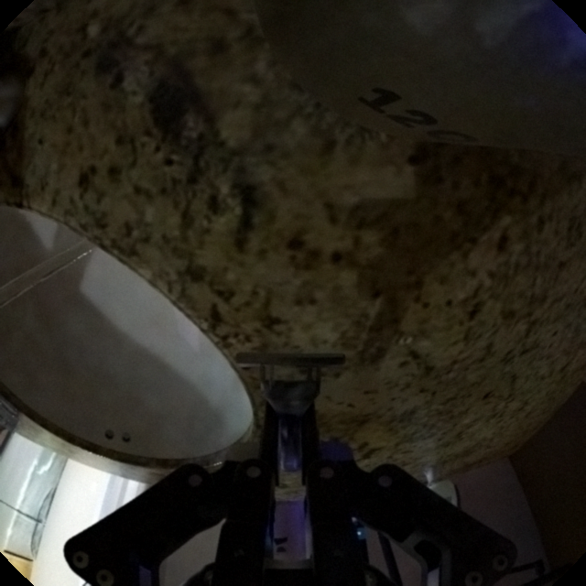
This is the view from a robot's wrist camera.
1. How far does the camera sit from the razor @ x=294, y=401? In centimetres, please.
approximately 9.4 cm
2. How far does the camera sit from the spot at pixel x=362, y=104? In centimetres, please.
approximately 4.4 cm
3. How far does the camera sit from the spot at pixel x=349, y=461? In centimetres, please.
approximately 8.0 cm
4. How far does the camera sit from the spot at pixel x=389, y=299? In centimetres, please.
approximately 13.7 cm
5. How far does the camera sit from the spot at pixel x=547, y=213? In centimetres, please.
approximately 10.8 cm
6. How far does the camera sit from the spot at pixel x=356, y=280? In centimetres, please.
approximately 13.0 cm
